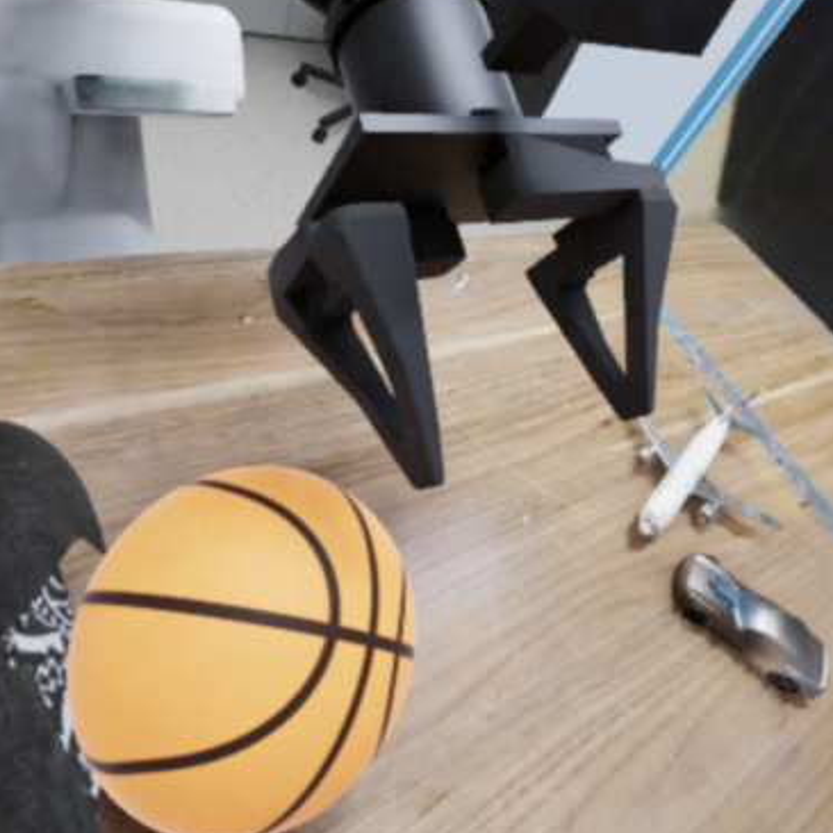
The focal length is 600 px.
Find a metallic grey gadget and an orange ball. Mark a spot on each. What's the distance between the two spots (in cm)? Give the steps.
Metallic grey gadget: at (788, 642), depth ~ 32.8 cm
Orange ball: at (224, 608), depth ~ 16.6 cm
Gap across the image ~ 27.4 cm
Depth gap = 32.8 - 16.6 = 16.2 cm
Distance = sqrt(gap across the image**2 + depth gap**2) = sqrt(27.4**2 + 16.2**2) = 31.8 cm
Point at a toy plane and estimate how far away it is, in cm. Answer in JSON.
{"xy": [661, 504], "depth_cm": 36.2}
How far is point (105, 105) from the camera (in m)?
0.511
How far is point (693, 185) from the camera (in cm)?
190.5
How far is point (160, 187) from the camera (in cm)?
169.6
